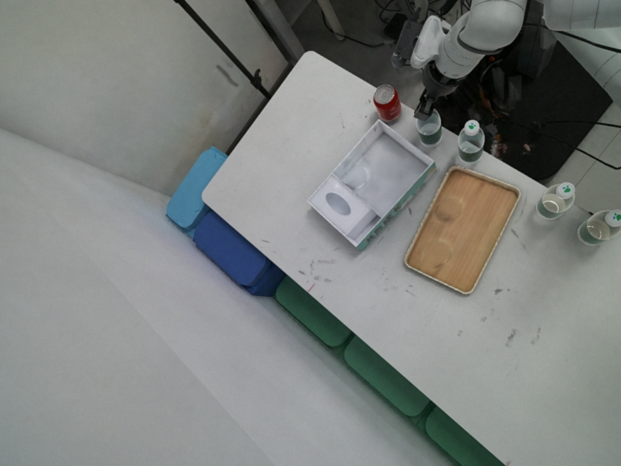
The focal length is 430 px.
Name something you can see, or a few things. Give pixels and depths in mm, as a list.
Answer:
- white box (365, 213): 1131 mm
- water bottle (602, 232): 892 mm
- wooden tray (469, 246): 1099 mm
- red drink can (386, 94): 1133 mm

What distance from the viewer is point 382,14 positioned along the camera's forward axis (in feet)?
6.230

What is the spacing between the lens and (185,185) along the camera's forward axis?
4.902 feet

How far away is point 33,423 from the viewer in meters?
0.449

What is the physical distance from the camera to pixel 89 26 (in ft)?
3.965

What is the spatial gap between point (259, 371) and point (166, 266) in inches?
14.94

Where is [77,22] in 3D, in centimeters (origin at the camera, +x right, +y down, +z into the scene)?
(-64.0, -58.0, 117.9)

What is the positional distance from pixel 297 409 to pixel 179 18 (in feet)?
4.128

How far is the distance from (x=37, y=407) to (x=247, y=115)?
1650mm

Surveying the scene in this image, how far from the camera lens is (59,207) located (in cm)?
98.0

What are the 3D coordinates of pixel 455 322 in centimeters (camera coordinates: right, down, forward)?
(36.6, 22.6, 108.3)

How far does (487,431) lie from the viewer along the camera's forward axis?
101.7cm

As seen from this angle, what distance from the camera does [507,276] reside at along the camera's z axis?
1.062m

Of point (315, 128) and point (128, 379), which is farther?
point (315, 128)

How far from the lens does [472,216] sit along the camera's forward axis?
43.69 inches

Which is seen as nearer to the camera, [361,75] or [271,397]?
[271,397]

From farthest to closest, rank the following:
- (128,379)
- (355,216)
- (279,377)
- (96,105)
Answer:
(96,105) → (355,216) → (279,377) → (128,379)

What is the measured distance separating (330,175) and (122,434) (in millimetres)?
828
